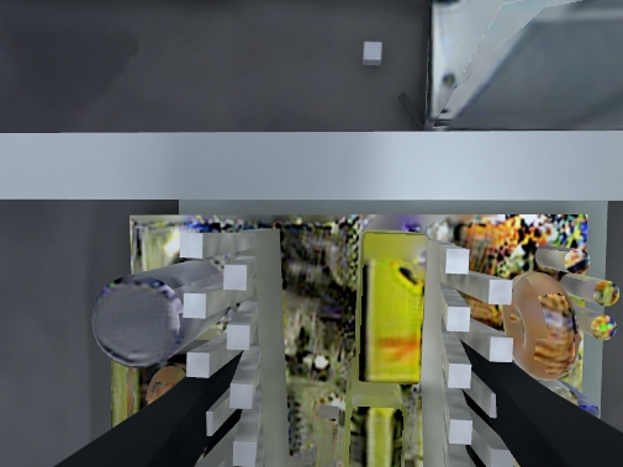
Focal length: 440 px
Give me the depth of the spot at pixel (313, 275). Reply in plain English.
The spot at pixel (313, 275) sits about 133 mm away.

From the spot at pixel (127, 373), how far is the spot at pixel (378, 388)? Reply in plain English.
I'd say 68 mm.

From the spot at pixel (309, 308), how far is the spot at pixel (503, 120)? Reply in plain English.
Estimated: 78 mm.

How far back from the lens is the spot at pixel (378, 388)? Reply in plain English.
Looks like 103 mm.

